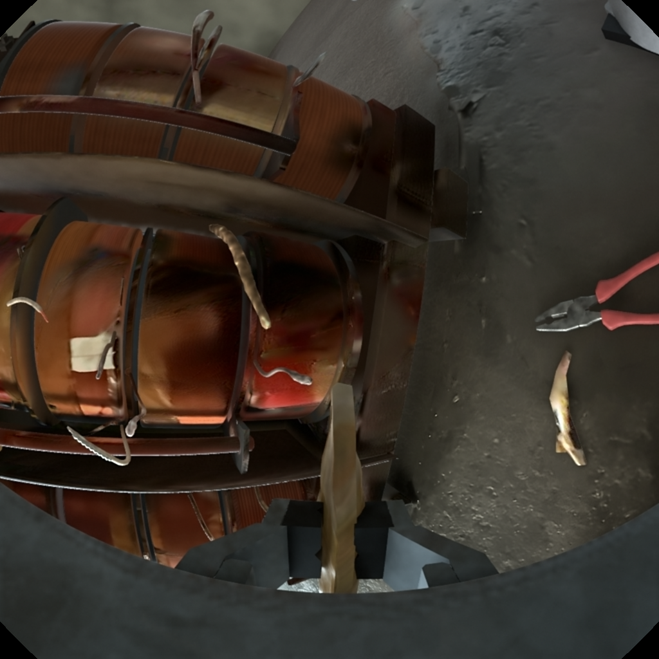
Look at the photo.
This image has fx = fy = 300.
Work out how far the long thin curved scrap near (562,410) is from the camera's viewpoint. (in inches) 10
What's the range from the camera to the red handled pliers near (617,318) (inches)? 8
What's the depth of point (288,73) in this frame (inches)? 11
How far is the jagged tapering shard near (339,487) from where the picture was taken (inches)? 3
